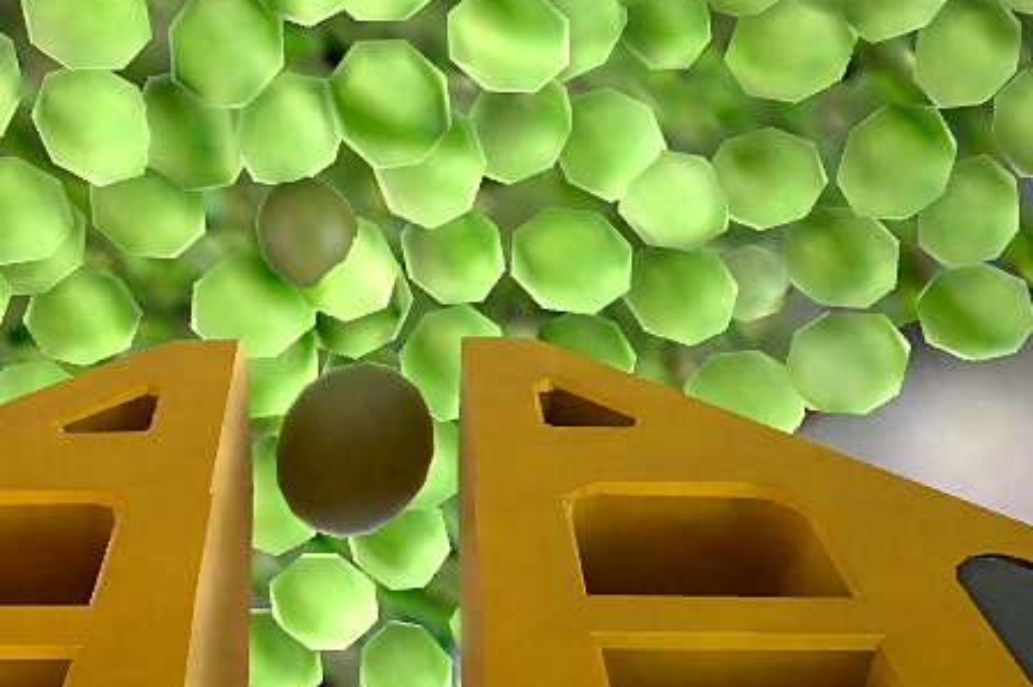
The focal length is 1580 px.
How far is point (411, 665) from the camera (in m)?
0.156
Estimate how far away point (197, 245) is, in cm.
15.3
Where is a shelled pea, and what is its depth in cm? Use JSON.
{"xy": [363, 471], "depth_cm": 9.2}
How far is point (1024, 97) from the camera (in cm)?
14.5
